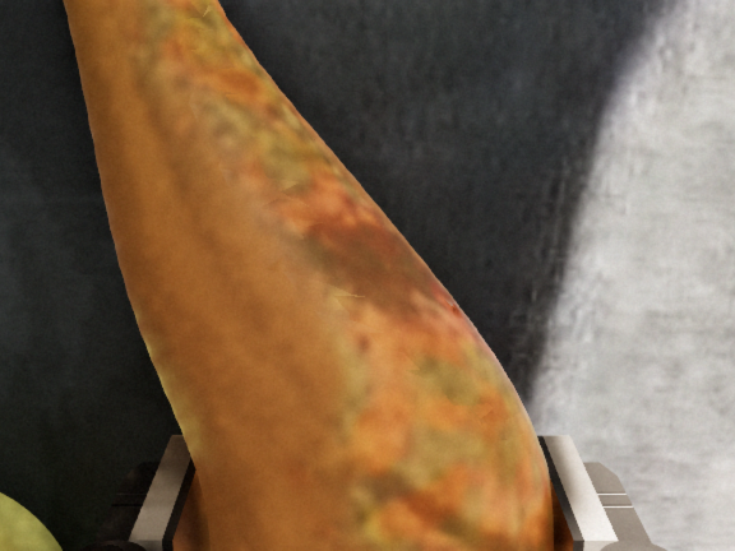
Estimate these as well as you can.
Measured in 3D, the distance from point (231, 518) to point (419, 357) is 1.6 inches.
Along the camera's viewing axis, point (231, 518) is 6.0 inches out.
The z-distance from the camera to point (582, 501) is 6.0 inches.
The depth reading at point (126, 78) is 5.9 inches.
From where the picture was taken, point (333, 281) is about 5.7 inches away.
